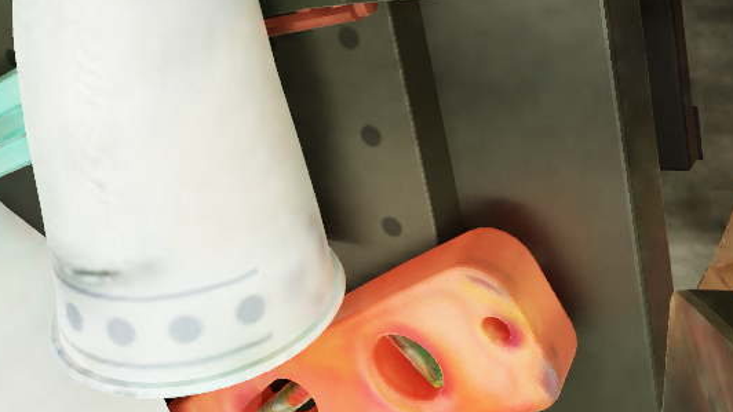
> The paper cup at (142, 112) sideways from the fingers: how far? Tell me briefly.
Roughly 3.3 cm to the left.
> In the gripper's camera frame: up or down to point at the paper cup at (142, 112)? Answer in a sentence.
Move up in the image.
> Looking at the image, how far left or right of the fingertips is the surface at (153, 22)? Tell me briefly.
Approximately 3.0 cm to the left.
